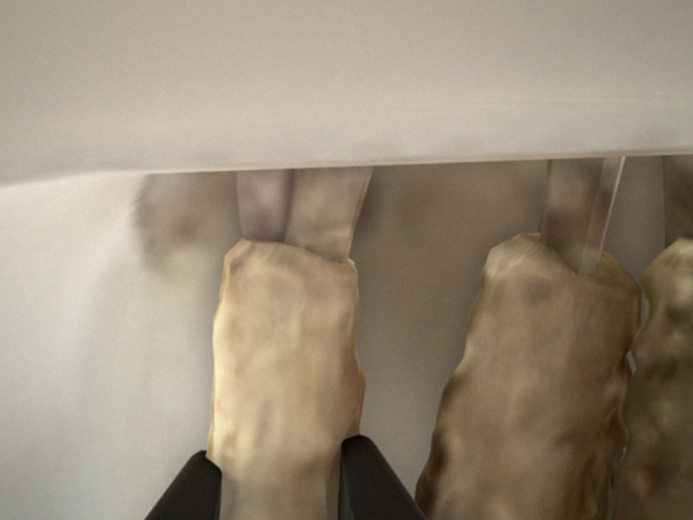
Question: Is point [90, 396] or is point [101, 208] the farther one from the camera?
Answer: Point [90, 396]

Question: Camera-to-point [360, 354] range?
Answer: 11.9 centimetres

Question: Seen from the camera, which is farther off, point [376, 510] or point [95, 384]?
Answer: Point [95, 384]

